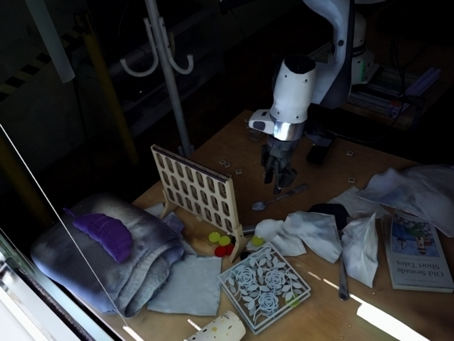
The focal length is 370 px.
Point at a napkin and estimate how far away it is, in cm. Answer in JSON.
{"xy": [303, 225], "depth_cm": 96.0}
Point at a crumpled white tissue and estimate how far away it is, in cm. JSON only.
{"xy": [272, 228], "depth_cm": 97.1}
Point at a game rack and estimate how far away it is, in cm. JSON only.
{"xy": [204, 213], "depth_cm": 97.8}
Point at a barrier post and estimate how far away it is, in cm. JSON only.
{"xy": [17, 180], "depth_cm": 144.2}
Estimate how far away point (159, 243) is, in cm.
91.3
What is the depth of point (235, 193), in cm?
113.2
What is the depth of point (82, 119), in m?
2.38
